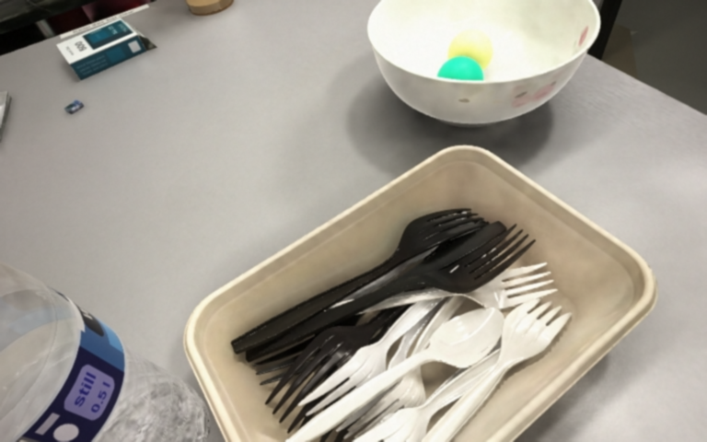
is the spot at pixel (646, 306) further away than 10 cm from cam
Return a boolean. true
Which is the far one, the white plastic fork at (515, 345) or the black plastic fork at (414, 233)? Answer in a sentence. Seen from the camera, of the white plastic fork at (515, 345) and the black plastic fork at (414, 233) the further one is the black plastic fork.
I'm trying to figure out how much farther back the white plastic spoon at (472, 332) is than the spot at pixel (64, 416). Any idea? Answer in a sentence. The front-to-back separation from the spot at pixel (64, 416) back to the white plastic spoon at (472, 332) is 12.1 cm.
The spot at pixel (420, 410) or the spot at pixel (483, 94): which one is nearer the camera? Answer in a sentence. For the spot at pixel (420, 410) versus the spot at pixel (483, 94), closer to the camera is the spot at pixel (420, 410).
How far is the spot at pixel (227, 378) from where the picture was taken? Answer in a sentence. In this image, the depth of the spot at pixel (227, 378) is roughly 22.8 cm.
